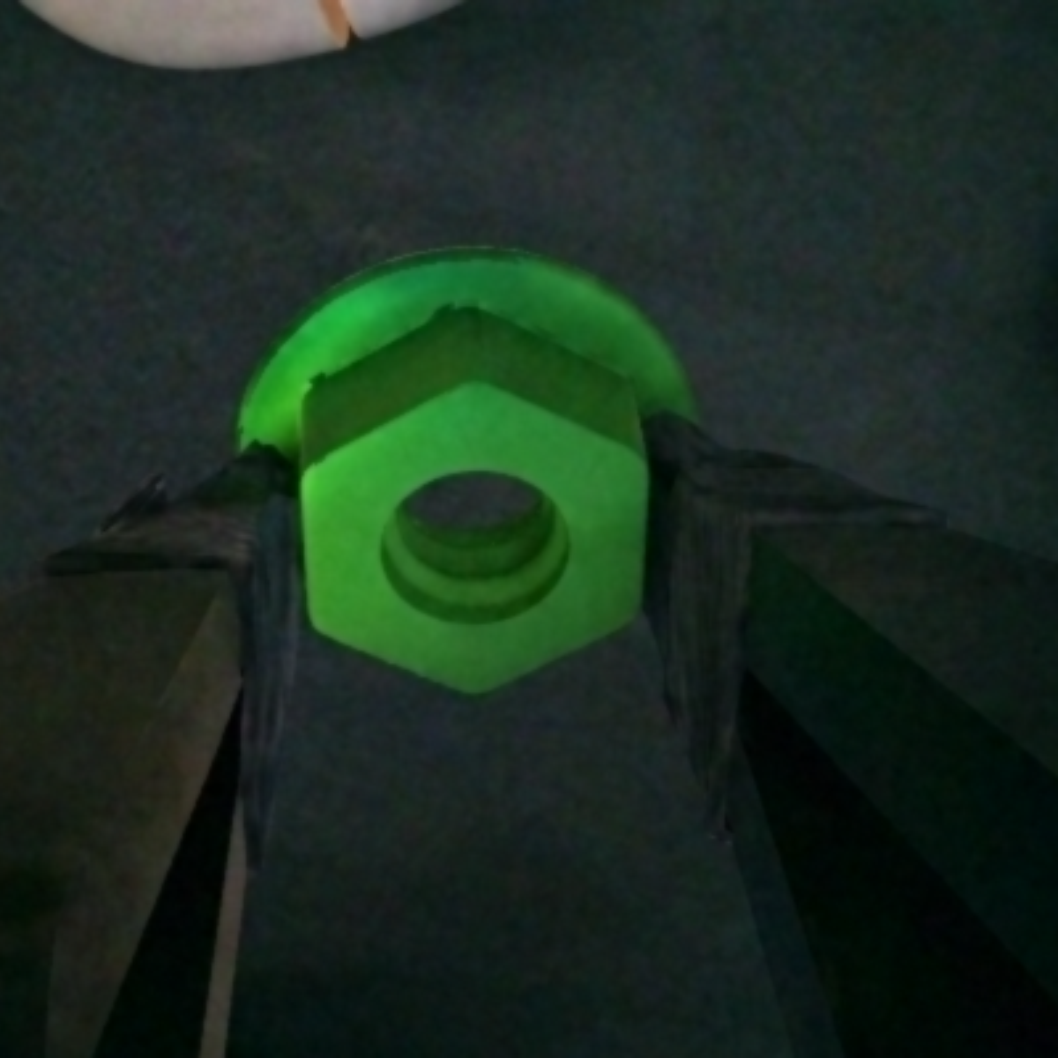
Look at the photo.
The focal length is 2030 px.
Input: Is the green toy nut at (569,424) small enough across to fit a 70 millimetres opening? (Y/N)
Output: Y
